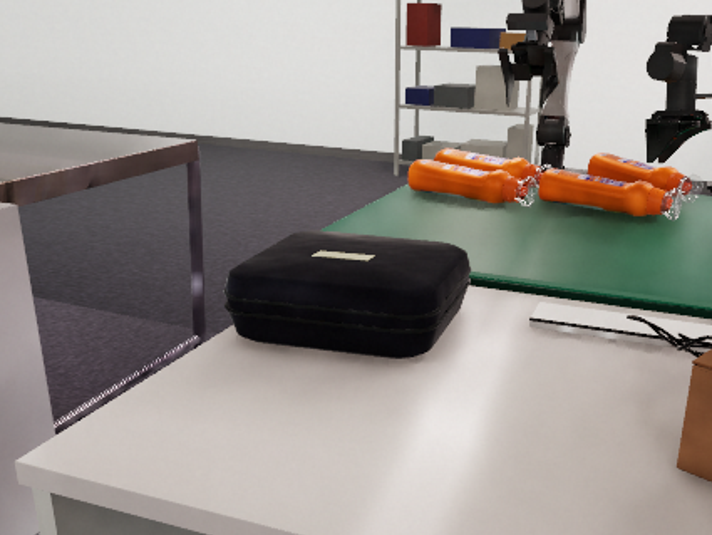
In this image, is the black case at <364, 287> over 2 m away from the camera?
no
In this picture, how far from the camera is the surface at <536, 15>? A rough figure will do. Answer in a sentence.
The surface at <536, 15> is at a depth of 1.5 m.
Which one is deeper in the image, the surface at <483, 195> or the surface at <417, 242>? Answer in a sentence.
Looking at the surface at <417, 242> and the surface at <483, 195>, the one further back is the surface at <483, 195>.
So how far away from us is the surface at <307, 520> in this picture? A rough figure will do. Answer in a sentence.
The camera sees the surface at <307, 520> at a depth of 0.6 m.
